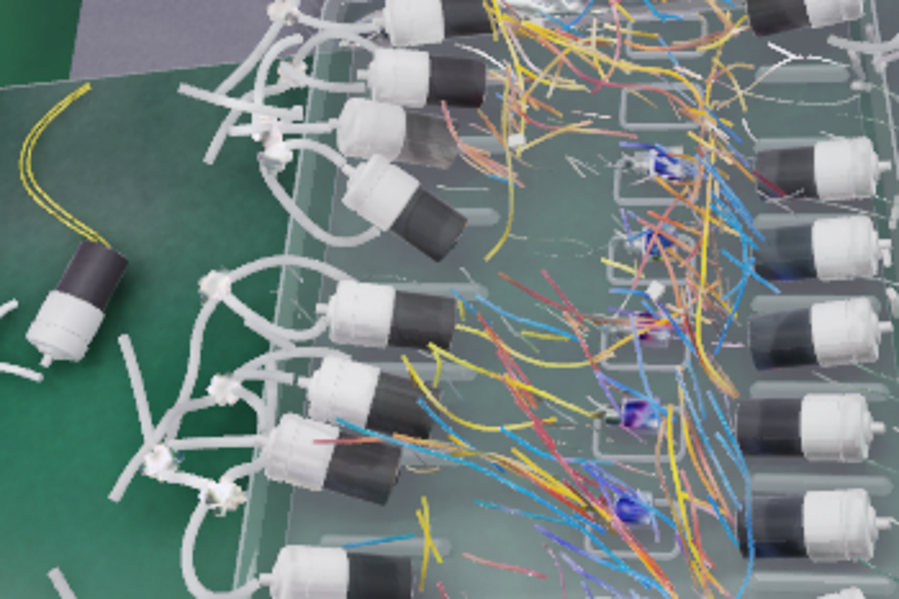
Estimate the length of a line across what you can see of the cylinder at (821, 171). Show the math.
True size ≈ 5.6 cm
Endpoints: (765, 178), (890, 164)
Apparent size = √((890 - 765)² + (178 - 164)²) = 126 px
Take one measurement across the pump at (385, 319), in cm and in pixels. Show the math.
True size ≈ 2.6 cm
Endpoints: (383, 346), (389, 285)
Apparent size = √((389 - 383)² + (346 - 285)²) = 61 px
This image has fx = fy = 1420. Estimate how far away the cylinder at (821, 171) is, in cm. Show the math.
Distance = focal length × true size / apparent size = 1420 × 5.6 / 126 = 63.1 cm
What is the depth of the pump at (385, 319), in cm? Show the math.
Distance = focal length × true size / apparent size = 1420 × 2.6 / 61 = 60.5 cm
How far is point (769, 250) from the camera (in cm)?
62.0
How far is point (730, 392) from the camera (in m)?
0.59
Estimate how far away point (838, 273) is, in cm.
61.4
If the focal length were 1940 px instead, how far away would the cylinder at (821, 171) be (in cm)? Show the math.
Distance = focal length × true size / apparent size = 1940 × 5.6 / 126 = 86.2 cm
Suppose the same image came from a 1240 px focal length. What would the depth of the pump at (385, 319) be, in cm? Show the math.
Distance = focal length × true size / apparent size = 1240 × 2.6 / 61 = 52.9 cm
